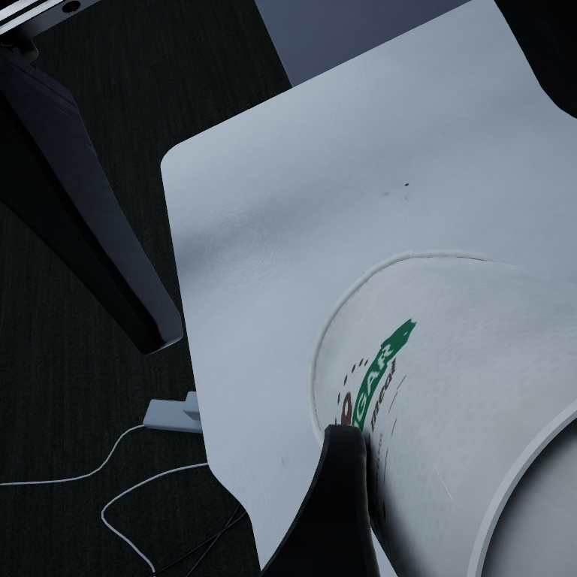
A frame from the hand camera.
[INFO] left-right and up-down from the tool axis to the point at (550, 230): Right: 14.9 centimeters and down: 4.9 centimeters.
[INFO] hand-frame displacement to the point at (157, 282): Left: 7.6 centimeters, up: 2.2 centimeters and forward: 3.7 centimeters.
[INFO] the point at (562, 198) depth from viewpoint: 47.6 centimeters.
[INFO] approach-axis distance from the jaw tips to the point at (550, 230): 35.4 centimeters.
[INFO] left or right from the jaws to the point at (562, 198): Right.
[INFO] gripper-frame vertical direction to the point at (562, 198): Down.
